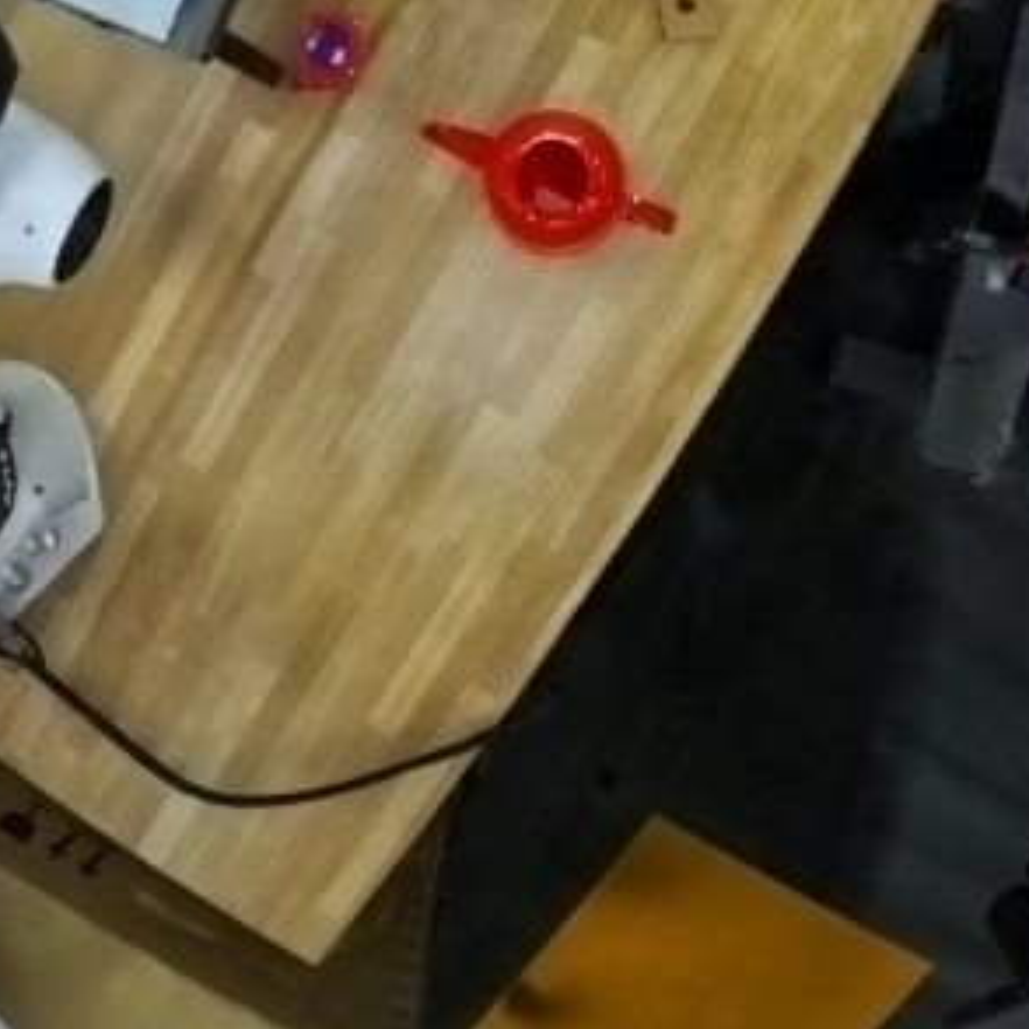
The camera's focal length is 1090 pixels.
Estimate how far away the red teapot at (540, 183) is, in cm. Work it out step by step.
Actual size ≈ 10.2 cm
Edges: (495, 223), (604, 129)
Size in pixels = sqrt((604 - 495)^2 + (223 - 129)^2) = 144 px
Depth = focal length * actual size / size in pixels = 1090 * 10.2 / 144 = 77.2 cm
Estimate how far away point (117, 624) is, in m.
0.91
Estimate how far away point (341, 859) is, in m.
0.89
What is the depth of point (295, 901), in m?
0.90
